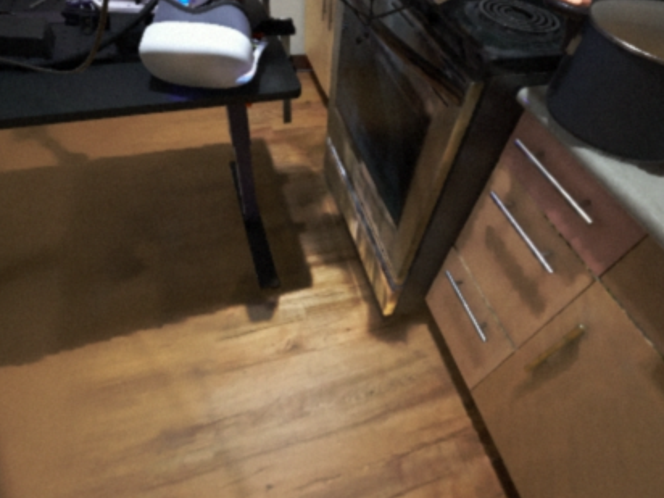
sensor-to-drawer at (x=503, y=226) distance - 0.793 m
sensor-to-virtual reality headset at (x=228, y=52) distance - 0.617 m
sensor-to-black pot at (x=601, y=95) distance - 0.485 m
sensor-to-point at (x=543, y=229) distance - 0.687 m
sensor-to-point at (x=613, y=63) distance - 0.458 m
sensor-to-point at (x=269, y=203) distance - 1.595 m
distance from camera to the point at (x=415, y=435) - 1.107 m
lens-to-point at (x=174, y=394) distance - 1.134 m
